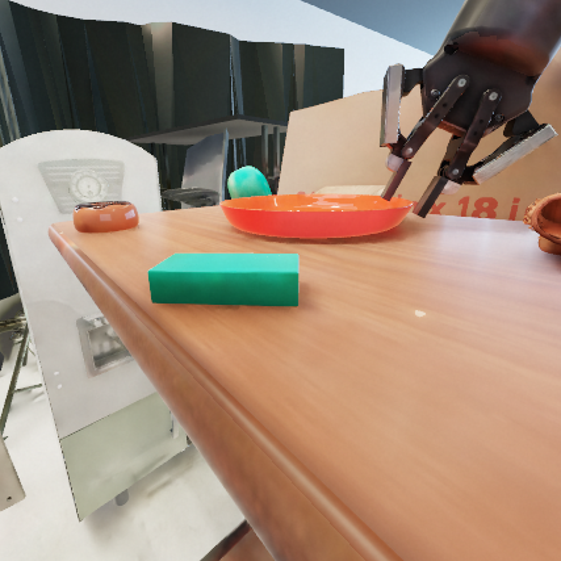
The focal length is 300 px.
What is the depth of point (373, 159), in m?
0.43
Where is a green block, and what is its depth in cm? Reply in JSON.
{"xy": [205, 272], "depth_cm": 11.7}
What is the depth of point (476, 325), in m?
0.10
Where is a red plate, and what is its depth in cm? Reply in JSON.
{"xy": [264, 212], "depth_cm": 22.4}
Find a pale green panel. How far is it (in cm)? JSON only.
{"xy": [99, 465], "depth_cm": 64.1}
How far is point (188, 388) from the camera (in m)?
0.08
